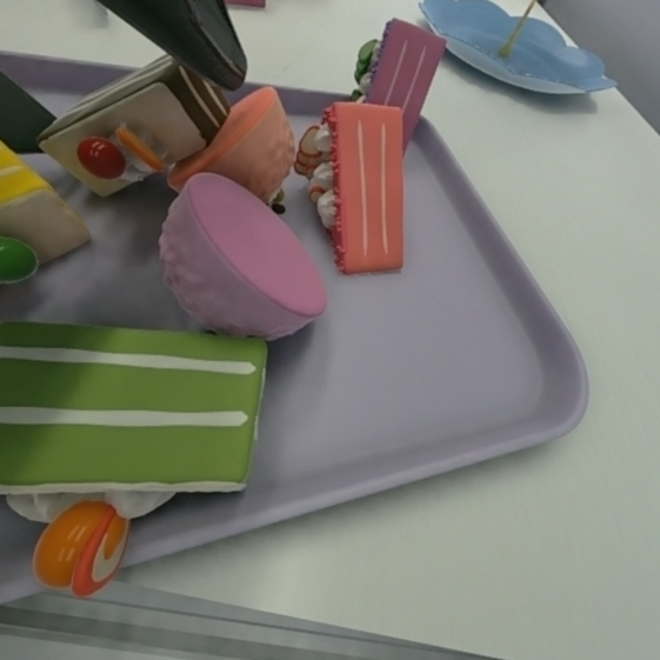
The purple cake wedge lies at roughly six inches from the camera.
Width-wise, the pink purple cake near column 274, row 293 comes in at two inches.
Along its longest axis, the coral red cake near column 352, row 188 measures three inches.
The camera is separated from the coral red cake near column 352, row 188 by five inches.
